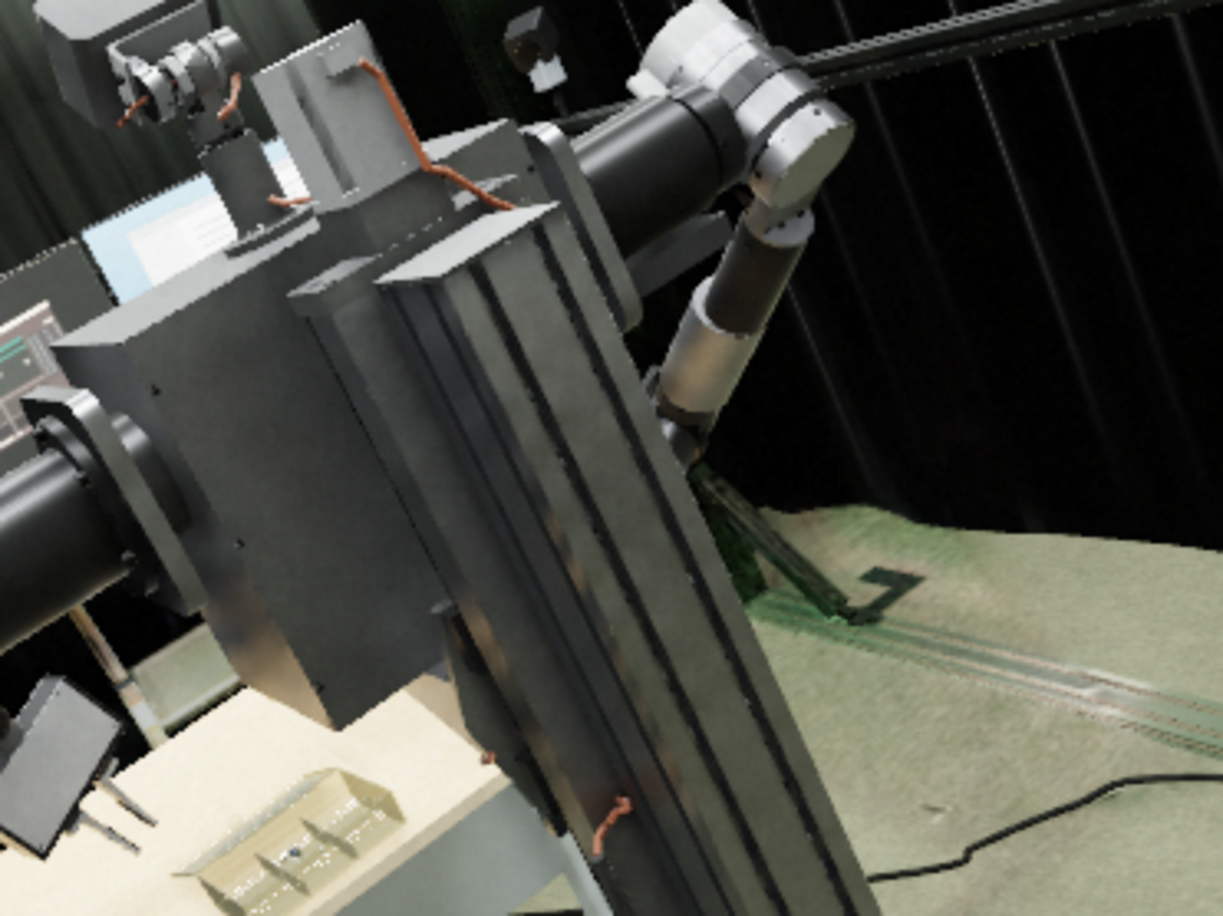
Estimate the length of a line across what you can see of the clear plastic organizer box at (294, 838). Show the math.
True span ≈ 19.1 cm
Edge pixels: (214, 902), (369, 781)
Span in pixels = √((369 - 214)² + (902 - 781)²) = 197 px
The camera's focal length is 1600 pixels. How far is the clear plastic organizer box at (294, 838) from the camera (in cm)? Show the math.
Depth = focal length · true span / span in pixels = 1600 · 19.1 / 197 = 155.1 cm
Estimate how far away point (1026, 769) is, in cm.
220.4
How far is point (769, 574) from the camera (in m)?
3.124
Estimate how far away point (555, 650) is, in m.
0.933
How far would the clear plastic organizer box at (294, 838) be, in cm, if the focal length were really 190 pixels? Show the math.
Depth = focal length · true span / span in pixels = 190 · 19.1 / 197 = 18.4 cm
